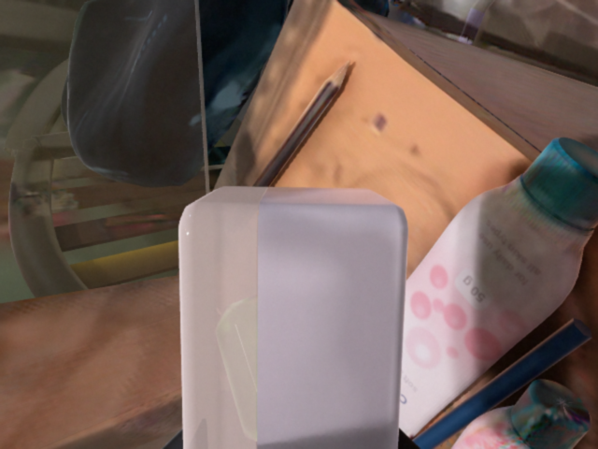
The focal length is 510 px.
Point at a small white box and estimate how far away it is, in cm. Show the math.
Pixel: (302, 352)
Edge pixels: (180, 317), (404, 317)
Span in the image = 404 − 180 = 224 px
Real span ≈ 3.6 cm
Depth = focal length × real span ÷ span in the image = 510 × 3.6 ÷ 224 = 8.2 cm
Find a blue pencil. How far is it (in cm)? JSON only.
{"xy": [526, 370], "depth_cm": 17.8}
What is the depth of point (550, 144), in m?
0.152
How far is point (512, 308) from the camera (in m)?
0.172
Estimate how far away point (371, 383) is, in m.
0.083
